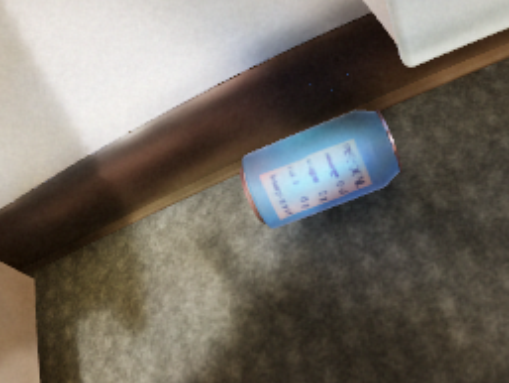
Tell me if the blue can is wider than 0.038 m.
yep
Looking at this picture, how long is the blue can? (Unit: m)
0.122 m
